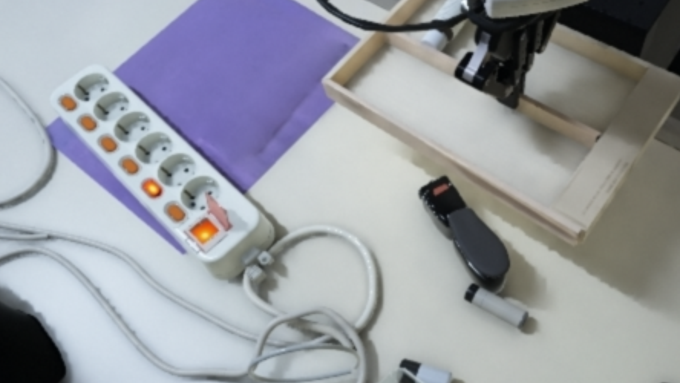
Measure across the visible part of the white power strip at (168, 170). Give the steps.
True size ≈ 7.7 cm
Endpoints: (139, 200), (192, 147)
Apparent size = √((192 − 139)² + (200 − 147)²) = 75 px
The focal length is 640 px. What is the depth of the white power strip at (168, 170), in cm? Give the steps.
Depth = focal length × true size ÷ apparent size = 640 × 7.7 ÷ 75 = 65.7 cm
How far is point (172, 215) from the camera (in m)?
0.64
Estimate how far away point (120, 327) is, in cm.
62.6
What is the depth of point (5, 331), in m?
0.59
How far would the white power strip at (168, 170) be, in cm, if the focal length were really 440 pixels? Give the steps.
Depth = focal length × true size ÷ apparent size = 440 × 7.7 ÷ 75 = 45.2 cm
